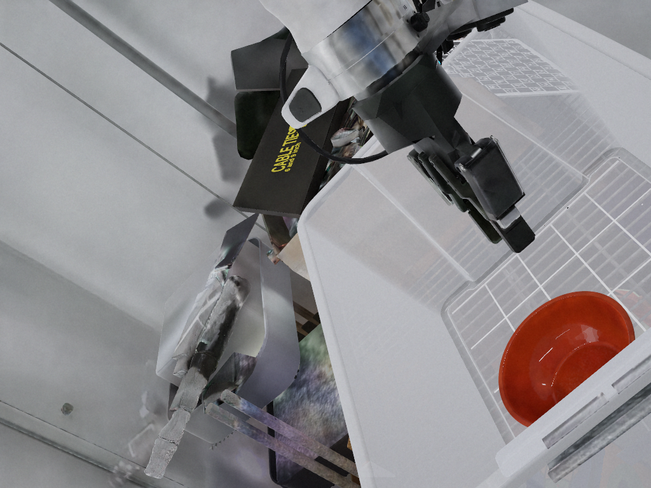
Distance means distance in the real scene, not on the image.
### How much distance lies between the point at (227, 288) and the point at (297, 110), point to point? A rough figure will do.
89 cm

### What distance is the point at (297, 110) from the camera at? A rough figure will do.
57 cm

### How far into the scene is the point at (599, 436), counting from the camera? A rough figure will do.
44 cm

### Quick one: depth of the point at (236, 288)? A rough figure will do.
142 cm

